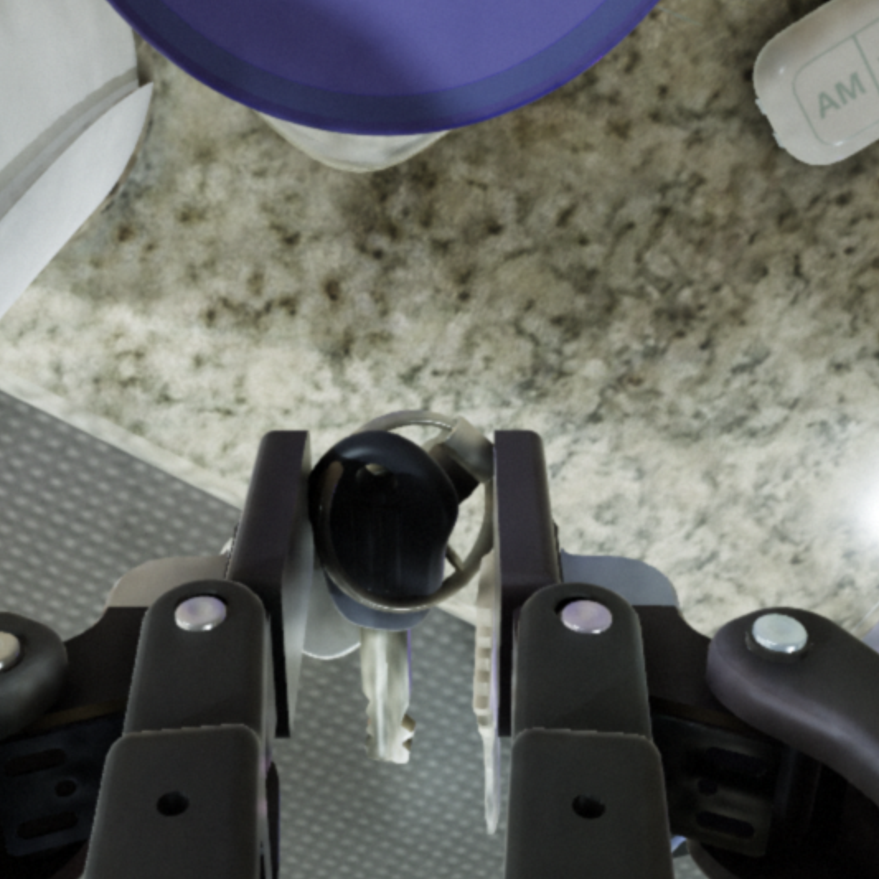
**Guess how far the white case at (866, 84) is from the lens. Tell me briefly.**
It's 35.1 cm away.

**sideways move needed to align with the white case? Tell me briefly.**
Roughly 13.3 cm to the right for the white case.

